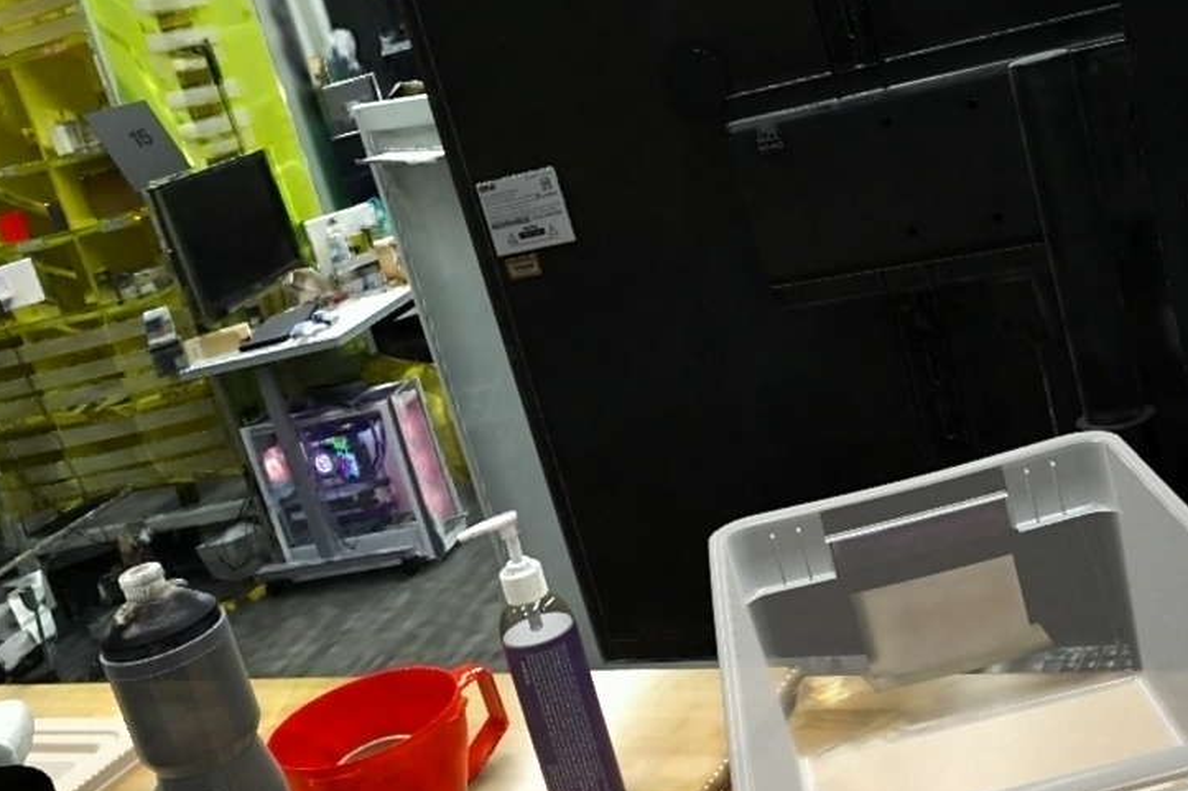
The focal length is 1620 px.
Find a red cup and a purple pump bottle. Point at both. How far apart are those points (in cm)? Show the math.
Red cup: pixel (308, 755), depth ≈ 114.3 cm
Purple pump bottle: pixel (537, 670), depth ≈ 101.3 cm
Gap in the image plane ≈ 19.2 cm
Depth gap = 114.3 - 101.3 = 13.0 cm
Distance = sqrt(gap in the image plane^2 + depth gap^2) = sqrt(19.2^2 + 13.0^2) = 23.2 cm
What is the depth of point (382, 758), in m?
1.042
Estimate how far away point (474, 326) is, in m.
2.807
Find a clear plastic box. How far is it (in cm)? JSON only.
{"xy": [1091, 750], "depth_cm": 97.7}
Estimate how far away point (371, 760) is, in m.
1.040
